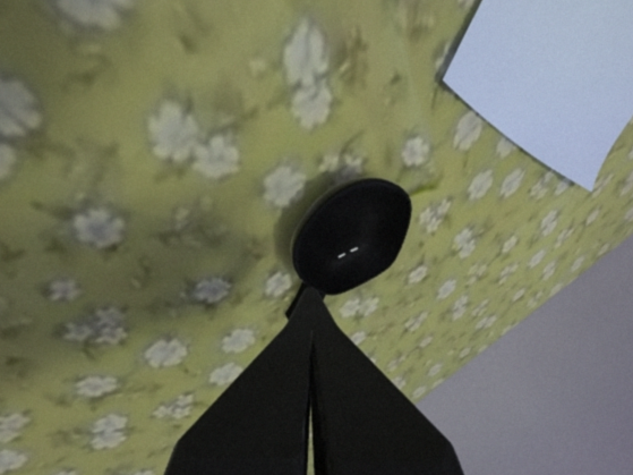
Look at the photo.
The distance between the lens and the spot at pixel (504, 81) is 162 mm.
The distance between the camera and the black rounded container at (350, 213) comes out to 159 mm.
In the real scene, the spot at pixel (316, 465) and the black rounded container at (350, 213) are separated by 116 mm, point to point.
From where the picture was taken, the spot at pixel (345, 364) is about 59 mm away.
